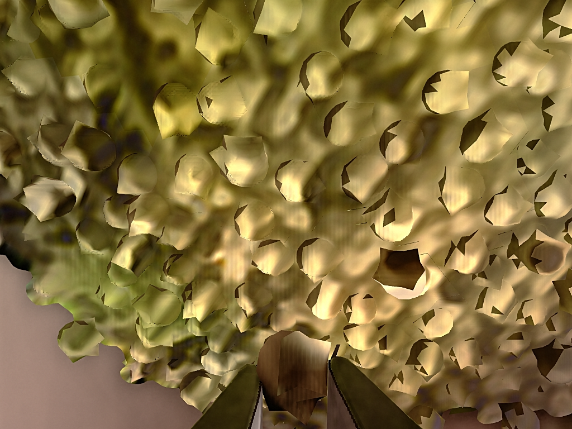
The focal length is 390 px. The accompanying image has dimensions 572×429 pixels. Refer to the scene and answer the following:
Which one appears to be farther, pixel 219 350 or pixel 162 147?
pixel 219 350

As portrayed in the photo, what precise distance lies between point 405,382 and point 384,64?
12.0 cm

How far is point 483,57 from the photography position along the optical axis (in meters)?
0.112

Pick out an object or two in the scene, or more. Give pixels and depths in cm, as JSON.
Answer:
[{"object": "brown seed pod", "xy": [292, 390], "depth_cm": 7.0}]

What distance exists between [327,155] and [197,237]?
0.050m

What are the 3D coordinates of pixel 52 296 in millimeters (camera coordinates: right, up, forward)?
(-87, -31, 146)

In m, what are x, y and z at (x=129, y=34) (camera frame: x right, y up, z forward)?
(-0.045, 0.052, 0.114)

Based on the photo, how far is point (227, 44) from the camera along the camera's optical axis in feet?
0.344

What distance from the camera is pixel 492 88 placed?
115mm

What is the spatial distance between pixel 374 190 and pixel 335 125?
22 mm

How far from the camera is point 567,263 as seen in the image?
5.74 inches

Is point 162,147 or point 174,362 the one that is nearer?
point 162,147

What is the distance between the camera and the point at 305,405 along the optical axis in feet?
0.232

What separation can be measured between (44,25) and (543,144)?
15.4 cm

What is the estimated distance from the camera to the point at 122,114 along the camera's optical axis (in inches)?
4.73

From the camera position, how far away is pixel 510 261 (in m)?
0.139

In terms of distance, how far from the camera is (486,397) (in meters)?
0.169
